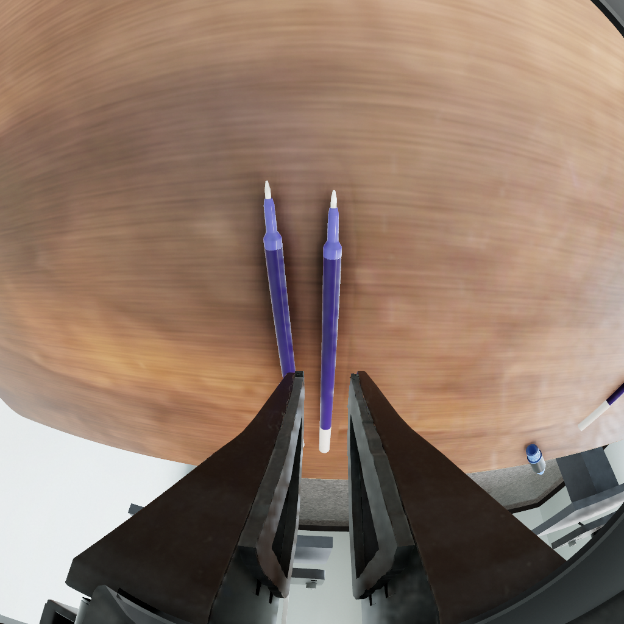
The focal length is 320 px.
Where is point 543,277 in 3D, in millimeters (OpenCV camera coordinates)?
(84, -13, 93)

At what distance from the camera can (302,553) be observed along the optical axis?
0.256 metres

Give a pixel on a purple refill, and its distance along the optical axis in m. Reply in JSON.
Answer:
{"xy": [333, 268], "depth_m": 0.092}

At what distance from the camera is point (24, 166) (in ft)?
0.251

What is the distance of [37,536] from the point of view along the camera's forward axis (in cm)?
38.2

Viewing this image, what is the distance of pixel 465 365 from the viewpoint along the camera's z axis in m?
0.119

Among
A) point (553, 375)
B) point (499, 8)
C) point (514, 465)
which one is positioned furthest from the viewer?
point (514, 465)

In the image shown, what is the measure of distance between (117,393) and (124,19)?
169 millimetres

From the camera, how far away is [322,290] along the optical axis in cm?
10.0

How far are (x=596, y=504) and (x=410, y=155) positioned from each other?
46.6 centimetres

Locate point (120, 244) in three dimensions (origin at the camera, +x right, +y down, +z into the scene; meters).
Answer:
(-0.067, -0.024, 0.096)

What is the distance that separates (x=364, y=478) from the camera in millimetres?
57

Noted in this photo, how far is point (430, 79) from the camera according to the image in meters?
0.063

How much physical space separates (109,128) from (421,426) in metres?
0.178

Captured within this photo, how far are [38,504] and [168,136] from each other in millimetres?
813

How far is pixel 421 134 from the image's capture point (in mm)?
72

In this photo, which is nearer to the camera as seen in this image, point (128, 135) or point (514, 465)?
point (128, 135)

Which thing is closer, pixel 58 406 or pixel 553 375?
pixel 553 375
